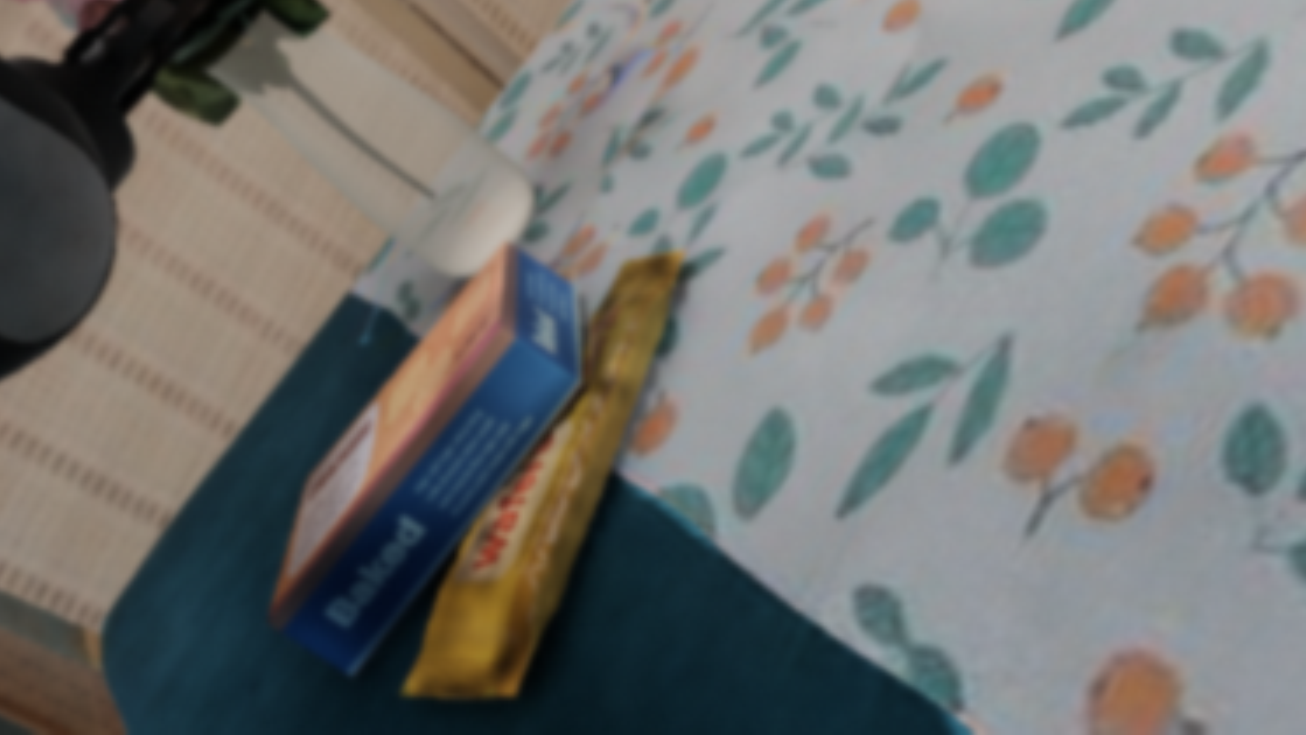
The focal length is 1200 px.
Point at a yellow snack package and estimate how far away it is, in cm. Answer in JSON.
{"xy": [516, 582], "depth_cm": 47.3}
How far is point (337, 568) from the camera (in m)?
0.53
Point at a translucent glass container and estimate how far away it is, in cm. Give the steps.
Location: (435, 169)
Edge pixels: (333, 185), (414, 87)
Apparent size = √((414 - 333)² + (185 - 87)²) = 127 px
True size ≈ 7.2 cm
Distance from the camera = focal length × true size / apparent size = 1200 × 7.2 / 127 = 68.0 cm
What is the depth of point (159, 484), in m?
1.04
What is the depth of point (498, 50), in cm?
110.3
